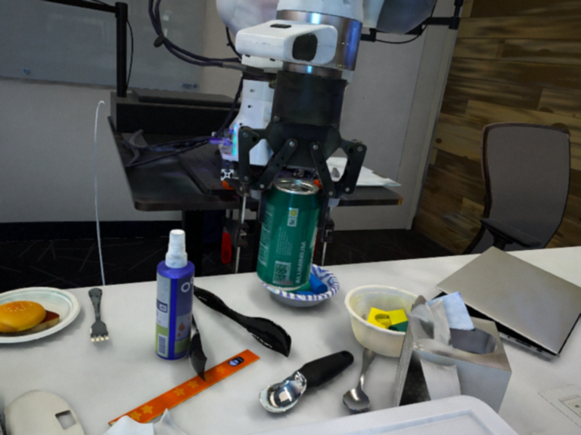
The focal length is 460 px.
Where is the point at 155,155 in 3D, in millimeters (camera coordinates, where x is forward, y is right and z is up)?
(1205, -351, 162)

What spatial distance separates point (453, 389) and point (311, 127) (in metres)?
0.323

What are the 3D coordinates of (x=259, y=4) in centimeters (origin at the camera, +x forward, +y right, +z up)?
(93.0, -6.1, 42.9)

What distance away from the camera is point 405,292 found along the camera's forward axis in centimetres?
81.8

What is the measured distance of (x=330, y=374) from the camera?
0.645 metres

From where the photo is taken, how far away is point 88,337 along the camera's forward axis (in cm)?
69.0

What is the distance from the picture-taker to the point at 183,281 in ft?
2.039

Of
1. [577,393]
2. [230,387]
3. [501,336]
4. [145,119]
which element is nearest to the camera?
[230,387]

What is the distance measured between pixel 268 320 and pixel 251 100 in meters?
0.526

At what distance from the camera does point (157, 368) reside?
0.643 meters

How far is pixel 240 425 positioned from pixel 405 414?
0.728 ft

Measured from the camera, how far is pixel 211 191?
93.0 cm

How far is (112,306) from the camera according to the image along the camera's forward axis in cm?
77.4

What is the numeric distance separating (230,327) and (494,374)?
15.96 inches

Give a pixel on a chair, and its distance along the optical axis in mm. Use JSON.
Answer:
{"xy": [532, 180], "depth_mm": 1899}

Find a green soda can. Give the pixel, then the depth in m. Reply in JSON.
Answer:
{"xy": [287, 223], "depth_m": 0.508}

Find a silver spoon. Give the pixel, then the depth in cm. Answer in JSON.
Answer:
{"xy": [351, 398], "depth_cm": 62.6}

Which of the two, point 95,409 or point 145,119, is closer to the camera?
point 95,409

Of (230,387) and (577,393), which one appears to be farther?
(577,393)

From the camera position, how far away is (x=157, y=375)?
24.73 inches
